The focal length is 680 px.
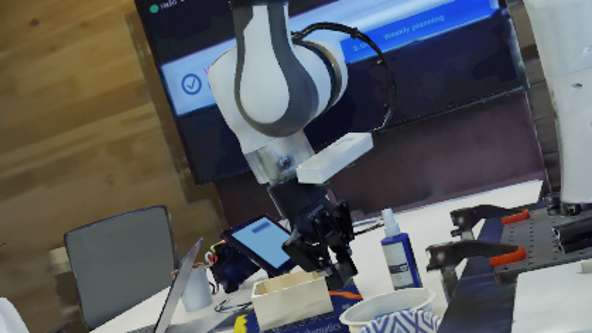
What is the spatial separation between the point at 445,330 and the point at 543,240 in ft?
0.779

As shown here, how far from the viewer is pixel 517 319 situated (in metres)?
0.539

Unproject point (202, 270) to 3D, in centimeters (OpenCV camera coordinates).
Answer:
(-24.0, 26.9, 176.7)

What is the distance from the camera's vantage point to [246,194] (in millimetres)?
2602

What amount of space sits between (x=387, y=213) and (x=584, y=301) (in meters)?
0.643

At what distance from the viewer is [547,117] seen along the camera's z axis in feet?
8.031

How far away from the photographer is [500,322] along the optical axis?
0.569 m

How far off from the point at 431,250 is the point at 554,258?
133 millimetres

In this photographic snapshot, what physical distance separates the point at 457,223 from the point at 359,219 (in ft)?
4.998

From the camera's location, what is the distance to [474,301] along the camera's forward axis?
65.2 cm

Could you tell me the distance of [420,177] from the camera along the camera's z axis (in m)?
2.343

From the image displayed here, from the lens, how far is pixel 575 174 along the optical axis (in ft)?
2.423

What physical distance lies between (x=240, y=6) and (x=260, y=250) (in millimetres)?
952

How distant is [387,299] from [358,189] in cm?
132.1

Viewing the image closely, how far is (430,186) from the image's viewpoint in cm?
233.5

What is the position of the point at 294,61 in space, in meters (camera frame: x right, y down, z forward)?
(-0.001, -0.118, 0.780)

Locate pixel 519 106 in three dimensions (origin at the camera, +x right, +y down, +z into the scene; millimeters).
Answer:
(722, -193, 2191)

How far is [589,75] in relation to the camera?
2.331 ft
